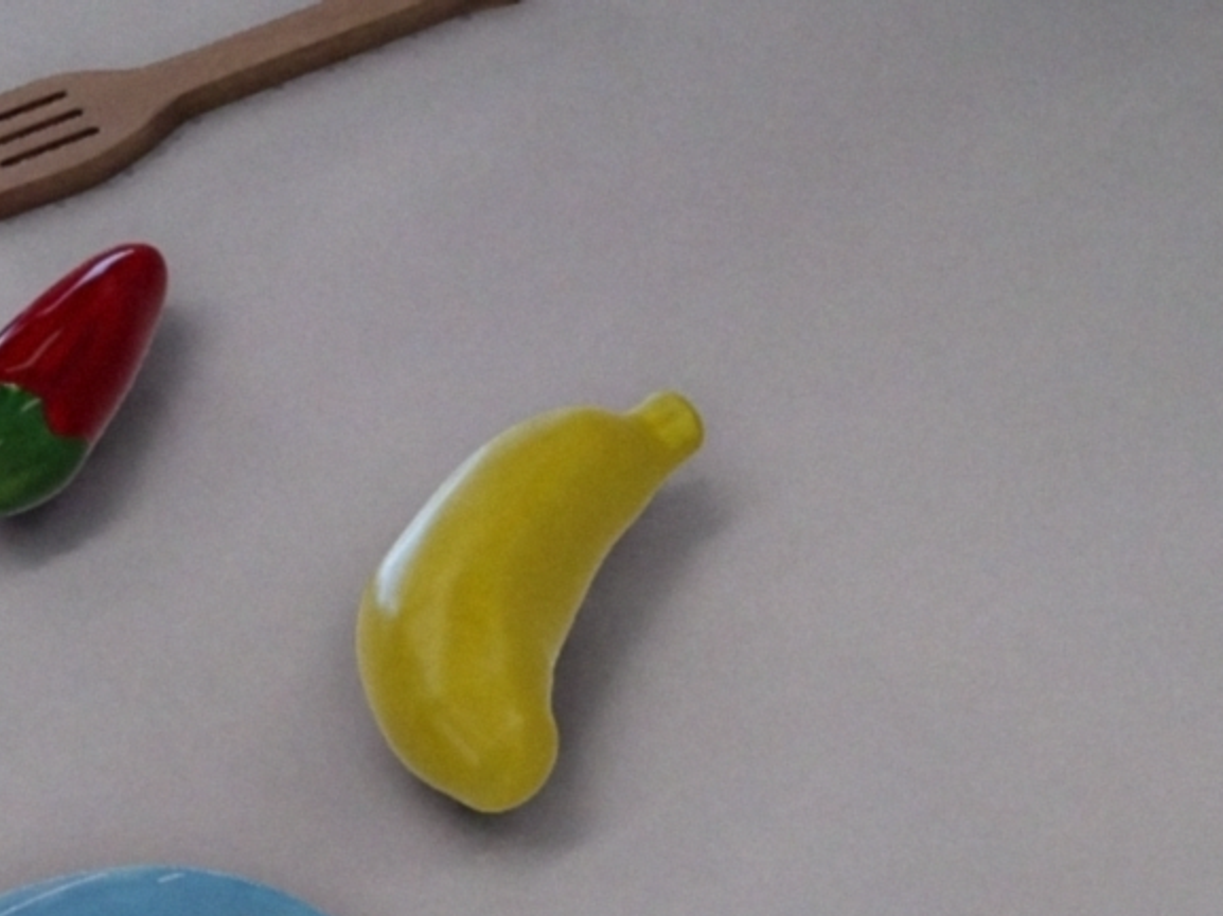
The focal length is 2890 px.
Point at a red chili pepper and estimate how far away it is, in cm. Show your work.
Position in the image: (64, 370)
Edge pixels: (3, 328), (103, 429)
Apparent span = √((103 - 3)² + (429 - 328)²) = 142 px
Real span ≈ 2.6 cm
Distance = focal length × real span / apparent span = 2890 × 2.6 / 142 = 52.9 cm
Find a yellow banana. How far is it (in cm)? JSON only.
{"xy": [535, 558], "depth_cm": 46.1}
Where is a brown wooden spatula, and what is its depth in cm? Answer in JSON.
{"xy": [58, 160], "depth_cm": 60.8}
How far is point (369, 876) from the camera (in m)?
0.454
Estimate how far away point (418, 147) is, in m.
0.602
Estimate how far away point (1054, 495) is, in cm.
49.3
